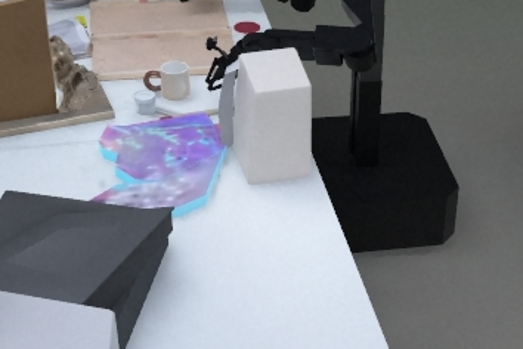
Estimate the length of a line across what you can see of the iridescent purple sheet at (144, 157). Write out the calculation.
Physical size ≈ 34.8 cm
Endpoints: (99, 150), (219, 170)
Size in the image = √((219 − 99)² + (170 − 150)²) = 122 px
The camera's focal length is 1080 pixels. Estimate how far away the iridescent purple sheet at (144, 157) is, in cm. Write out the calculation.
Depth = focal length × physical size ÷ size in the image = 1080 × 34.8 ÷ 122 = 308.1 cm
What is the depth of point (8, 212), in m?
2.578
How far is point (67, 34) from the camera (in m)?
3.525
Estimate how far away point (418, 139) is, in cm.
410.8
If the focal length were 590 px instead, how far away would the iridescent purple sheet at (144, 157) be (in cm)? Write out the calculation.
Depth = focal length × physical size ÷ size in the image = 590 × 34.8 ÷ 122 = 168.3 cm
